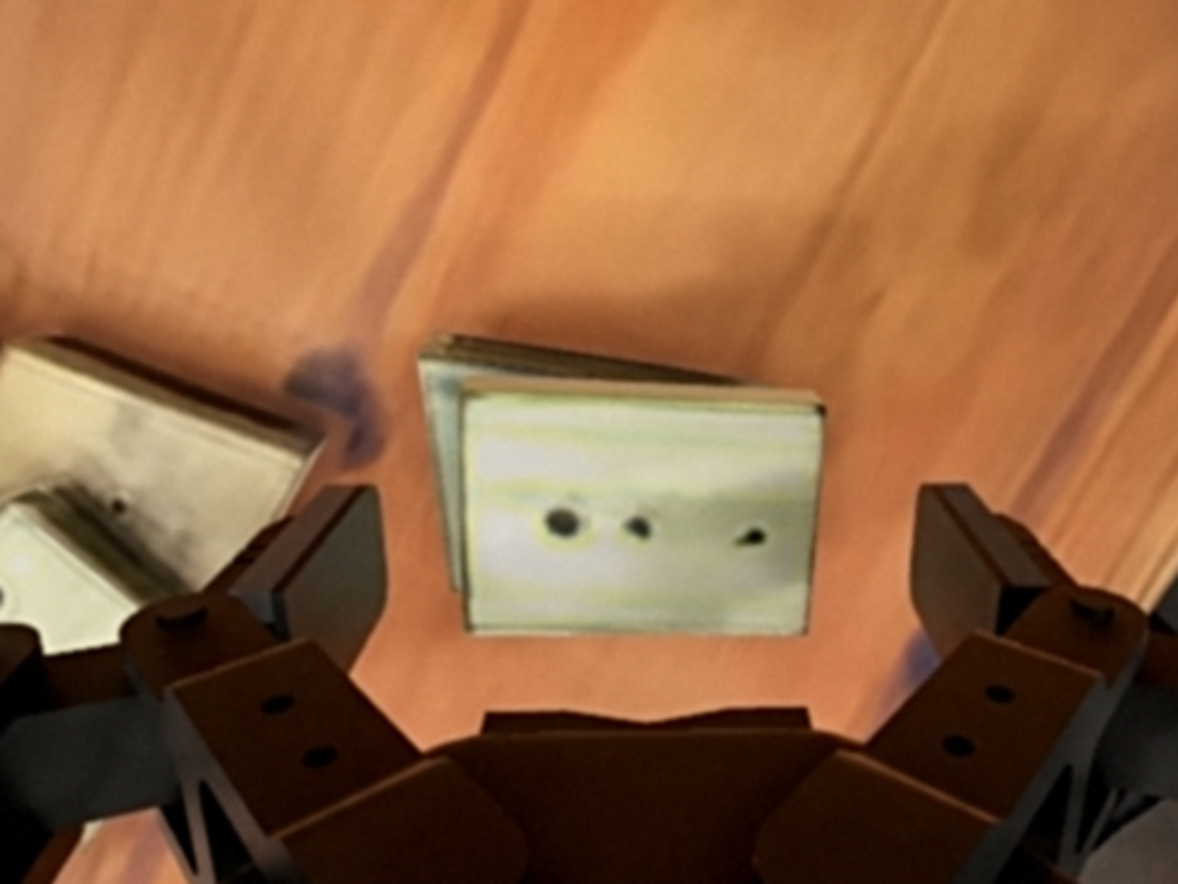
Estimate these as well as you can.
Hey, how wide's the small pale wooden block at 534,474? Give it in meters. Approximately 0.064 m
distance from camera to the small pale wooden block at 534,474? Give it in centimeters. Approximately 16.2 cm
